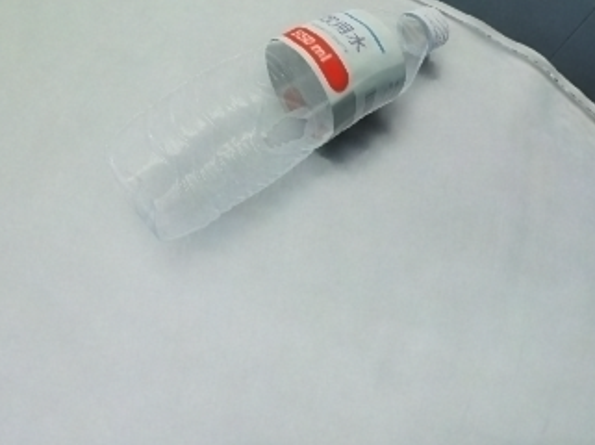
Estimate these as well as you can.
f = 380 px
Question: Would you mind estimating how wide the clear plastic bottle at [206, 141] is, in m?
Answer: Around 0.06 meters

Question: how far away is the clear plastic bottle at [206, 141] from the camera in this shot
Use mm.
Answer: Around 160 millimeters

